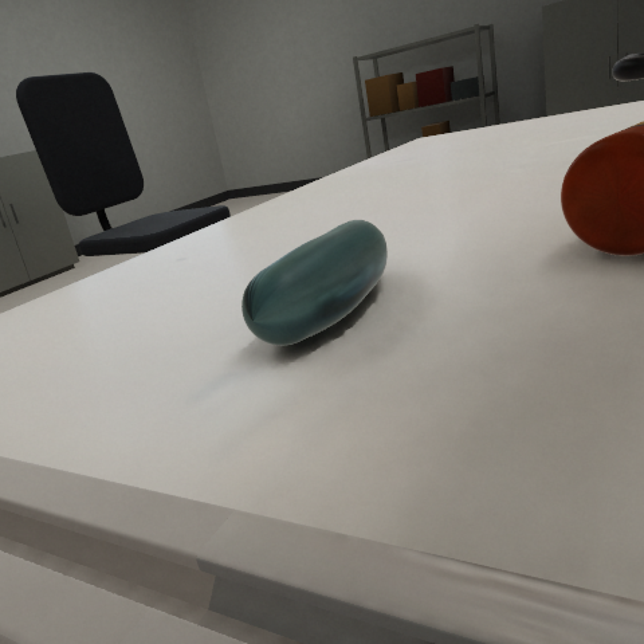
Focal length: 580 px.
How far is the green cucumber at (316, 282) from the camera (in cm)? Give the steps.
True span ≈ 2.1 cm
Opposite edges: (295, 248), (339, 320)
Apparent span = √((339 − 295)² + (320 − 248)²) = 84 px
Depth = focal length × true span / apparent span = 580 × 2.1 / 84 = 14.5 cm
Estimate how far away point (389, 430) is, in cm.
10.2
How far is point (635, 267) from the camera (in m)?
0.150
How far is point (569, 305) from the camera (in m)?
0.136
